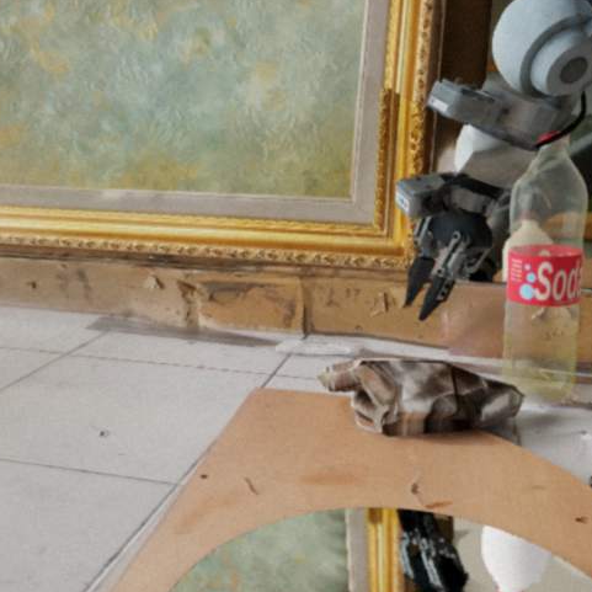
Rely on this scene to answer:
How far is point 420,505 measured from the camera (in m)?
0.618

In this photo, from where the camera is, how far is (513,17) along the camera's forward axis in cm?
65.3

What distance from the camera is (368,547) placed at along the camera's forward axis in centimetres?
55.1

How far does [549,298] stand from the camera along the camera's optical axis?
81.7 cm

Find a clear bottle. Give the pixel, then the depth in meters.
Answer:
(552, 278), 0.812 meters

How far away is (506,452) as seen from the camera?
2.357 feet

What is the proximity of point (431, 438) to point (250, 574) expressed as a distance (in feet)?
0.963

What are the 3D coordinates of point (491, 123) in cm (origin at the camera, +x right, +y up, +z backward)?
(18.4, 16.2, -67.8)

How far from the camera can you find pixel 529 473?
26.61 inches

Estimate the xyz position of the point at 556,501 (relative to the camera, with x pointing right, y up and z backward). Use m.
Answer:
(0.228, -0.180, -0.626)

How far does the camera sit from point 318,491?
639 millimetres

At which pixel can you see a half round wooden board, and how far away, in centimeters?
[284,446], 72.8 centimeters

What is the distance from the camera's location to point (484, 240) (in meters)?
0.724

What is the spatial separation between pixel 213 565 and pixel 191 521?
7.0 cm

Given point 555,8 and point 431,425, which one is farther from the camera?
point 431,425

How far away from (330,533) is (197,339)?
0.573 meters

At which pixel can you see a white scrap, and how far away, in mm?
(314, 346), 1039 mm

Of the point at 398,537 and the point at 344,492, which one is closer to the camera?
the point at 398,537

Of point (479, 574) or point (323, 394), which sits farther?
point (323, 394)

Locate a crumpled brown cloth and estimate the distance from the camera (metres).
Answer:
[453,399], 0.747 metres

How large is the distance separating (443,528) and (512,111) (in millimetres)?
380
